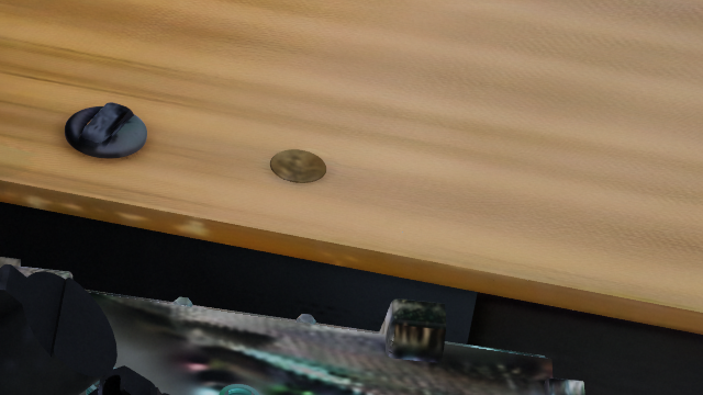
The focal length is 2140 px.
[INFO] direct distance the black round cap @ 125,128–the brown disc @ 315,167: 0.17 metres.
[INFO] range to the brown disc @ 315,167: 1.92 metres.
[INFO] depth at pixel 542,377: 1.38 metres.
[INFO] pixel 331,275 camera range: 1.88 metres.
[INFO] range to the black round cap @ 125,128: 1.91 metres.
[INFO] camera range to pixel 388,288: 1.88 metres.
